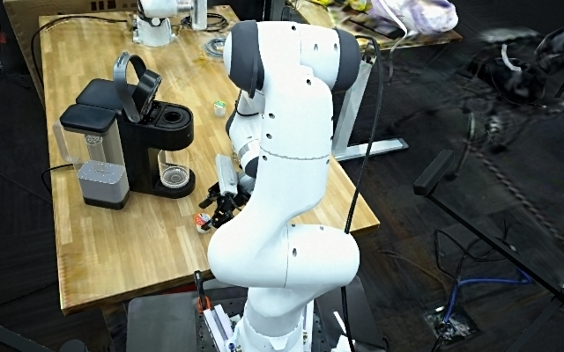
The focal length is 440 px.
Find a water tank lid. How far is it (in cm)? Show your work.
Pixel: (91, 122)
Edge pixels: (62, 113), (113, 122)
Size in the image = sqrt((113 - 62)^2 + (122 - 113)^2) = 52 px
True size ≈ 12.5 cm
Distance = focal length * true size / size in the image = 440 * 12.5 / 52 = 105.8 cm
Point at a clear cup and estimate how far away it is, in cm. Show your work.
Pixel: (170, 175)
Edge pixels: (159, 170), (189, 167)
Size in the image = sqrt((189 - 159)^2 + (170 - 167)^2) = 30 px
True size ≈ 8.6 cm
Distance = focal length * true size / size in the image = 440 * 8.6 / 30 = 126.1 cm
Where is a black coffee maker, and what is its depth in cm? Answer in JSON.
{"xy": [145, 124], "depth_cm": 115.5}
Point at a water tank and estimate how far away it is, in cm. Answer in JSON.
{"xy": [85, 151], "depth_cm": 112.5}
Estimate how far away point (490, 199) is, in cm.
258.2
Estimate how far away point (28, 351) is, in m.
0.54
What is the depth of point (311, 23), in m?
2.10
